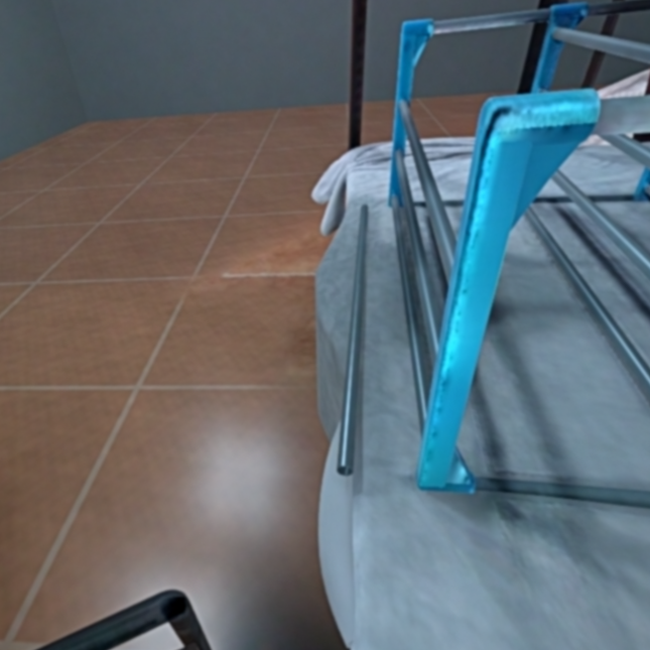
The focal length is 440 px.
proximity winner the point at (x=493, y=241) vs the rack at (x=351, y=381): The point at (x=493, y=241)
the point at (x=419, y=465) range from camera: 12.9 inches
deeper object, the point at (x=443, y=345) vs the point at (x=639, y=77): The point at (x=639, y=77)
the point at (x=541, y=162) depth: 8.0 inches
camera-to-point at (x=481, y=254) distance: 8.8 inches
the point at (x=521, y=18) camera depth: 25.8 inches
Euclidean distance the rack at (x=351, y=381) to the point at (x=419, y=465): 4.1 inches
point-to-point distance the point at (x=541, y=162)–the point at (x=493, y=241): 1.4 inches
